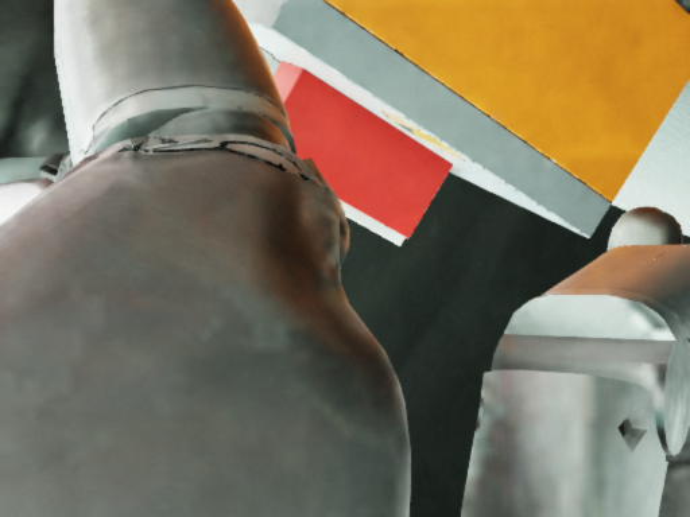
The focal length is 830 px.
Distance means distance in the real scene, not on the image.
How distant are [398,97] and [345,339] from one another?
0.077 m

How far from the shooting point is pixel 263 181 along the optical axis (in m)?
0.074

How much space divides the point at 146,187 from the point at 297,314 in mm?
18

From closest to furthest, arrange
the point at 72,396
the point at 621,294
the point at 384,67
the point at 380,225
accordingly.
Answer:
the point at 72,396
the point at 621,294
the point at 384,67
the point at 380,225

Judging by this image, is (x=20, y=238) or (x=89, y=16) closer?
(x=20, y=238)

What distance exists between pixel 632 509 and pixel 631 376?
0.011 meters

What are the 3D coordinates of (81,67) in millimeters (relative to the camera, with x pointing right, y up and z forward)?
(-27, 19, 84)

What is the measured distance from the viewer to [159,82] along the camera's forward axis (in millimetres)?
81

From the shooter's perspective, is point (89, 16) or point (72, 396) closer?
point (72, 396)

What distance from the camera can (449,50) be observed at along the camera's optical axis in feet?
0.436

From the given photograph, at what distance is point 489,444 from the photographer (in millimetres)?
68

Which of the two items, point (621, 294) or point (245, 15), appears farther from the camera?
point (245, 15)

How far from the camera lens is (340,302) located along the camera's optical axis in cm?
6.8

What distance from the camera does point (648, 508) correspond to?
0.215ft

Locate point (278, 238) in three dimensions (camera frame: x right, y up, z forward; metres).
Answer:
(-0.006, 0.002, 0.069)

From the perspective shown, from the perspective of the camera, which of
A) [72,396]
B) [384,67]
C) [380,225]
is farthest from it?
[380,225]

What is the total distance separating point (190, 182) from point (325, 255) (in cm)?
1.3

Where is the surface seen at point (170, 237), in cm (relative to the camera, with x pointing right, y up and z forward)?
(-1.3, 0.2, 6.3)

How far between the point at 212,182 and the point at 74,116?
22 mm

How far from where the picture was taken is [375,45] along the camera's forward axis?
12.8 cm

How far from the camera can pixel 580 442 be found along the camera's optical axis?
64 mm

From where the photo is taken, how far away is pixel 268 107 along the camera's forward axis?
86mm
